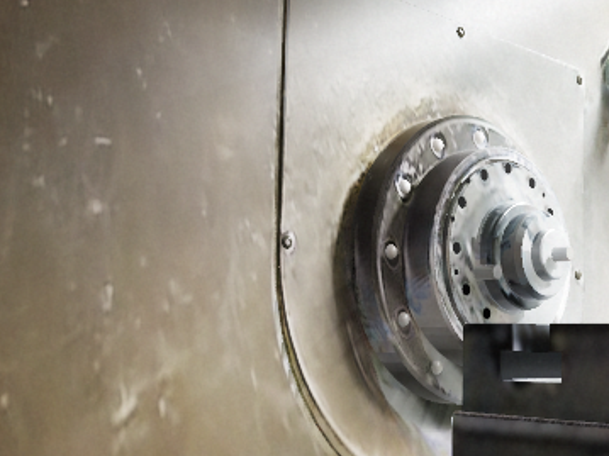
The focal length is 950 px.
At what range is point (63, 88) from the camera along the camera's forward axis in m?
0.49

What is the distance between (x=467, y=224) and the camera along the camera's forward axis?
23.24 inches

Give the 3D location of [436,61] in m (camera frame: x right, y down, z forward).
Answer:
(0.092, -0.114, 0.657)

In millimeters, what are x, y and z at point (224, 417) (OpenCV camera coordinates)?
(-43, 105, 530)

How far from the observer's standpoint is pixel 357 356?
59.1 cm

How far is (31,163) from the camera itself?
47.3 cm

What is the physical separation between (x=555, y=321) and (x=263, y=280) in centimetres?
22.2

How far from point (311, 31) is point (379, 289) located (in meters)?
0.16

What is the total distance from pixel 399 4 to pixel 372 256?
0.18m

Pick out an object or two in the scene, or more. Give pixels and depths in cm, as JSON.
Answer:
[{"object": "steel lathe chuck", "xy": [487, 211], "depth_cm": 60.4}]

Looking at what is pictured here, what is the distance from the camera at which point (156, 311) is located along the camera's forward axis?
0.51m

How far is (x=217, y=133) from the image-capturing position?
1.778 feet

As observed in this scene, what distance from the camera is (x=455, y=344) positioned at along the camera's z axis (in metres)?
0.59

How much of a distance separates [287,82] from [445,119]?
118 millimetres

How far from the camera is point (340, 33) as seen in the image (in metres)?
0.60
